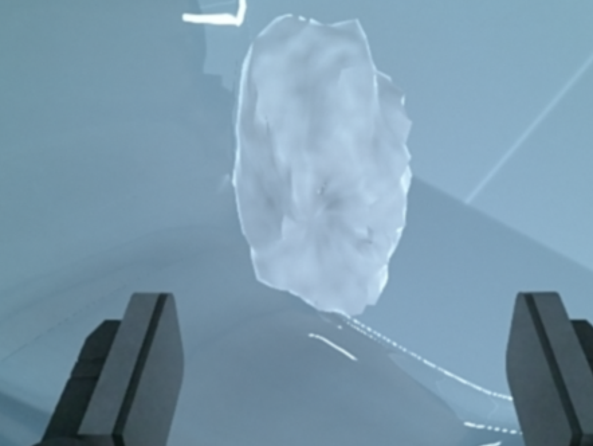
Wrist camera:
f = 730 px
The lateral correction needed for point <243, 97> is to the left.
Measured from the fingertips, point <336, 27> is 0.078 m away.
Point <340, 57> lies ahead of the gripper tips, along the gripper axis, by 0.061 m.
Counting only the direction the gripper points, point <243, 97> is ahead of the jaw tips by 0.068 m.
